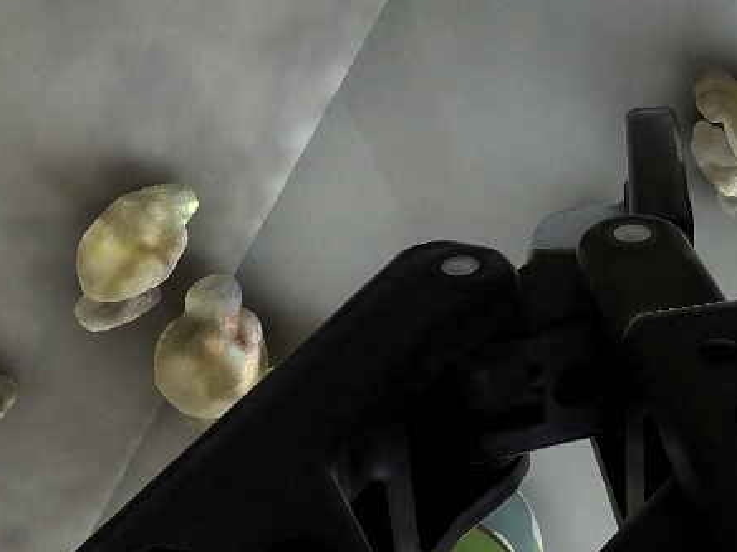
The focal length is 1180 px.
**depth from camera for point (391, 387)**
approx. 107 mm

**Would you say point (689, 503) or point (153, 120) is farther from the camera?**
point (153, 120)

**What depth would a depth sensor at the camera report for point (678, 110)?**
approx. 192 mm

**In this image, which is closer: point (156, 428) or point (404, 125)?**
point (404, 125)

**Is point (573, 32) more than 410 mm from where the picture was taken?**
no

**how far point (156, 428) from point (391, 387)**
approx. 143 mm

